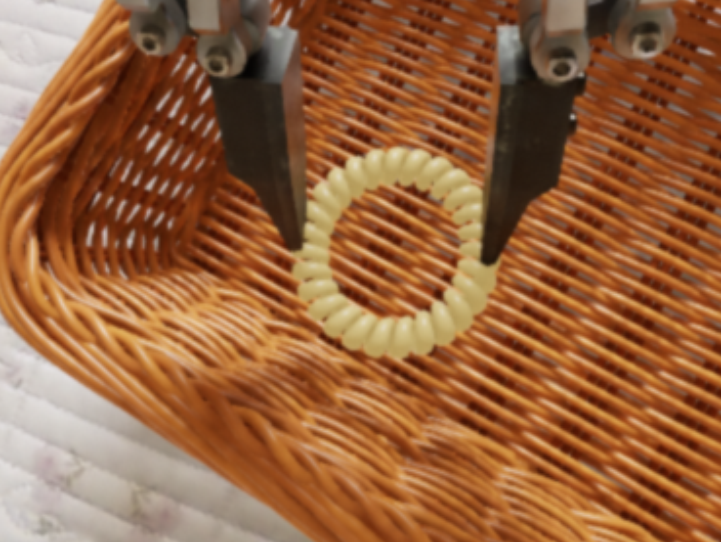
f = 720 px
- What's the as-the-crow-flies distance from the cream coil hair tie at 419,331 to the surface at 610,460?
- 7.4 centimeters.
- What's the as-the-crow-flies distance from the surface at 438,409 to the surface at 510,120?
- 10.9 centimeters.
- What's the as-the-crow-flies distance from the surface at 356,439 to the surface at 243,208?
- 8.4 centimeters.
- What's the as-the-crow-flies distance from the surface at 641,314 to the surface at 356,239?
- 8.3 centimeters.
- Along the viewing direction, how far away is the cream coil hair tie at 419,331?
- 17.6 centimeters.
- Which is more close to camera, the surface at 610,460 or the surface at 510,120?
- The surface at 510,120.
